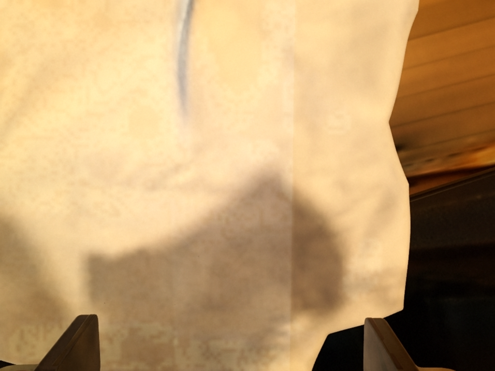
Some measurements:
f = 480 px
Input: From the tips of the fingers, how far forward along the approach axis is point (320,68)?
Output: ~13.9 centimetres
Input: From the tips of the fingers, how far forward along the approach axis is point (229,278)?
Output: ~14.3 centimetres
Input: From the tips of the fingers, how far forward along the approach axis is point (27,202)?
Output: ~15.8 centimetres
Input: left or right of the gripper, point (27,202)?
Output: Left
Input: Which direction and how far sideways to align the fingertips with point (229,278)?
Output: Left 0.7 centimetres
